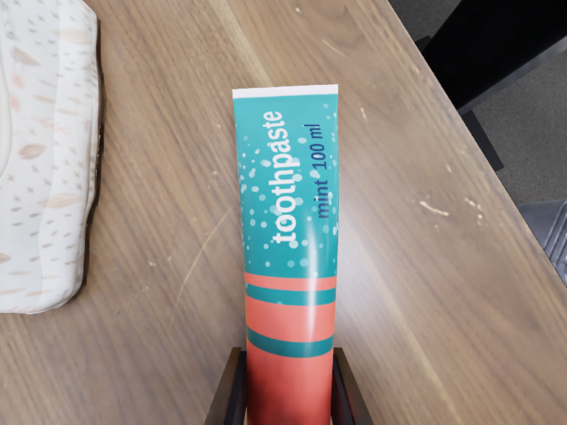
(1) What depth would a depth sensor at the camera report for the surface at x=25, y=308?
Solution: The surface at x=25, y=308 sits about 124 mm away.
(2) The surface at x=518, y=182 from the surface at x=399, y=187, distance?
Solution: Best guess: 1361 mm.
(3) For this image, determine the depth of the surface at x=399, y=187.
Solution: Around 157 mm.
